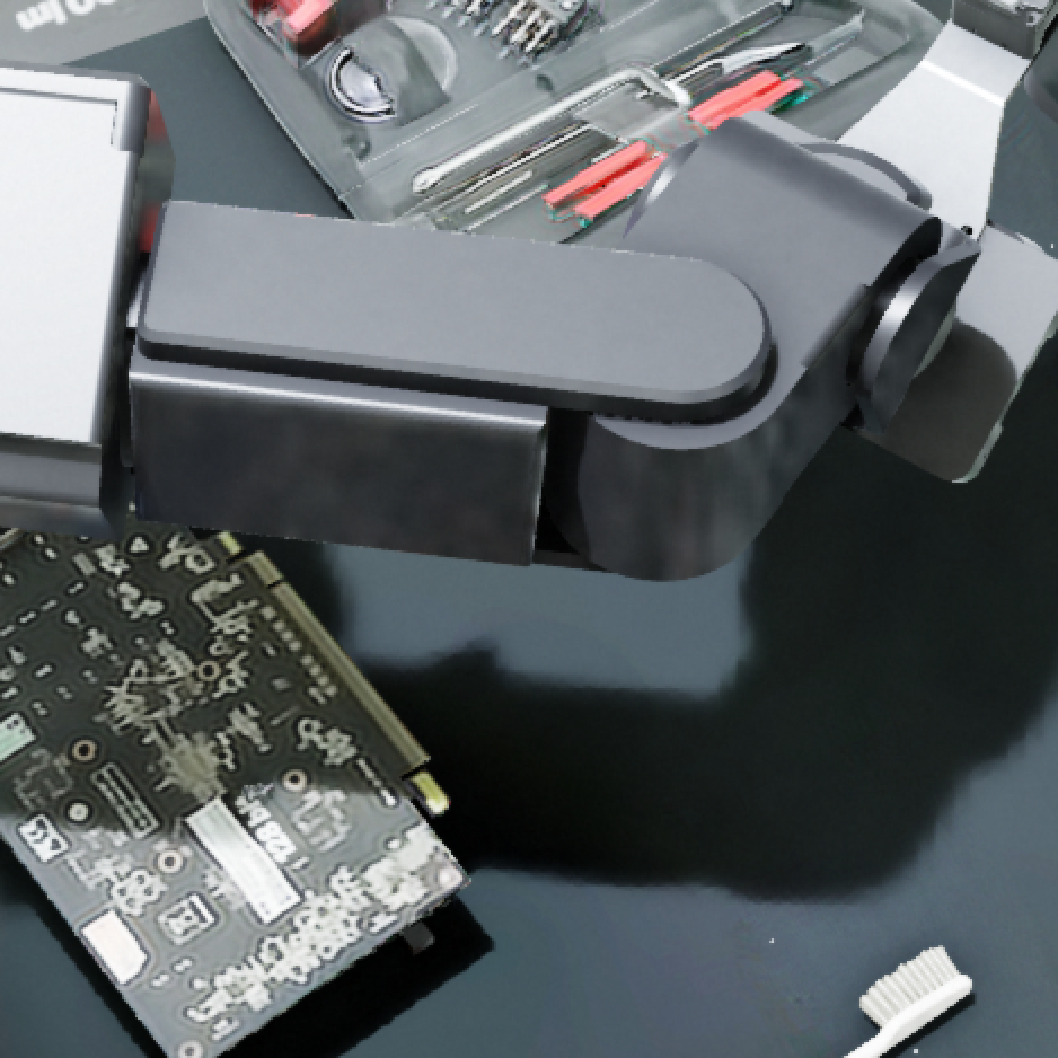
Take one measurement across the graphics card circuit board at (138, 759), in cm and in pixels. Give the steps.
Actual size ≈ 11.2 cm
Edge pixels: (17, 854), (320, 618)
Size in the image = √((320 − 17)² + (854 − 618)²) = 384 px
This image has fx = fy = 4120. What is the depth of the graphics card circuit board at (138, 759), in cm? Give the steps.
Distance from the camera = focal length × actual size / size in the image = 4120 × 11.2 / 384 = 120.2 cm
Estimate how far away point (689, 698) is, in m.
1.20
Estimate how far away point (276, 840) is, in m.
1.14
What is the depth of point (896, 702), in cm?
119.5
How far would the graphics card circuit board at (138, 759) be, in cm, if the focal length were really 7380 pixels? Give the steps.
Distance from the camera = focal length × actual size / size in the image = 7380 × 11.2 / 384 = 215.2 cm
